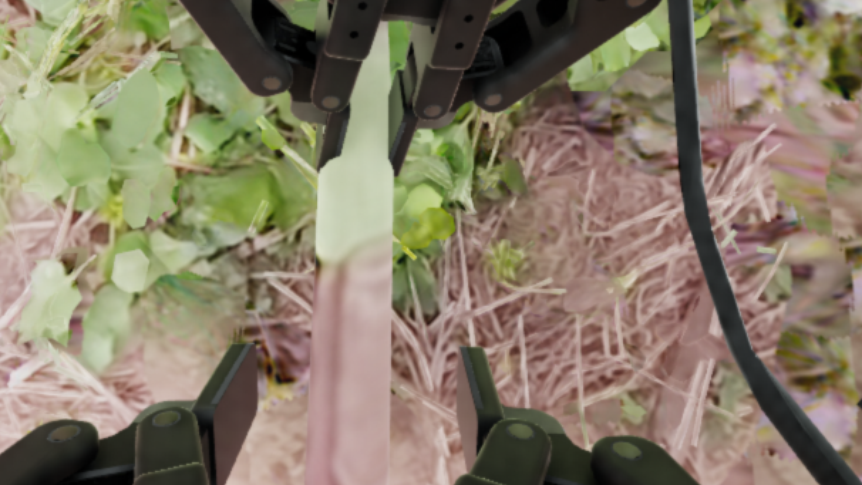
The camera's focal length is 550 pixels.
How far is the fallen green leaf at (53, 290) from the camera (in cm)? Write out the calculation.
Physical span ≈ 8.2 cm
Endpoints: (45, 345), (59, 256)
Span in the image = √((59 − 45)² + (345 − 256)²) = 90 px
Distance from the camera = focal length × physical span ÷ span in the image = 550 × 8.2 ÷ 90 = 50.1 cm
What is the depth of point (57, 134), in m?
0.516
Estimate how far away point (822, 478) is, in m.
0.108
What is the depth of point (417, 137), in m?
0.479
